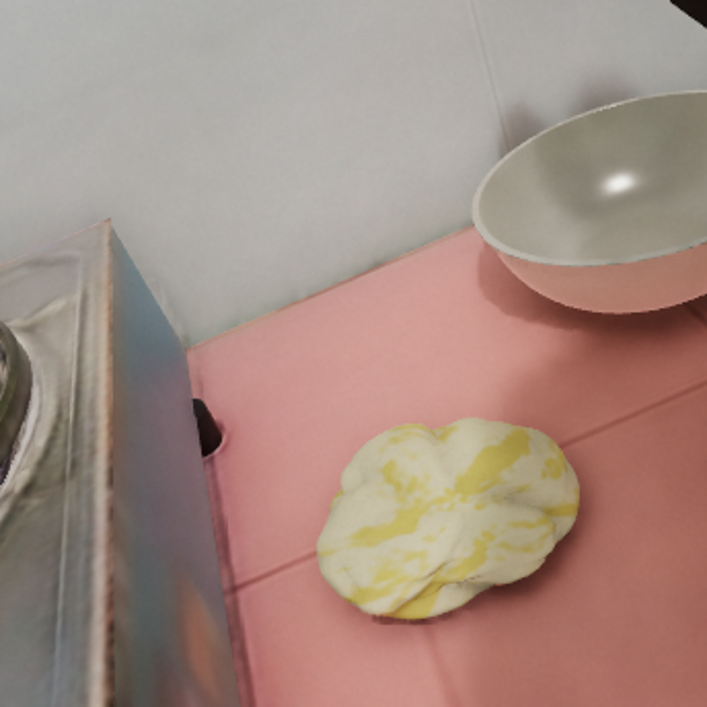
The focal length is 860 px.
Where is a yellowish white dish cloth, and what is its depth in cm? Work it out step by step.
Pixel: (379, 547)
Endpoints: (318, 566), (562, 455)
Apparent span = √((562 − 318)² + (566 − 455)²) = 268 px
Actual span ≈ 10.2 cm
Depth = focal length × actual span / apparent span = 860 × 10.2 / 268 = 32.7 cm
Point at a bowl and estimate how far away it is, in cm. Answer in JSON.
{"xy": [701, 179], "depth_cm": 44.6}
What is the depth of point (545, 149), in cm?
45.7
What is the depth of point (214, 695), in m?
0.266
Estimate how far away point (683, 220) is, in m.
0.443
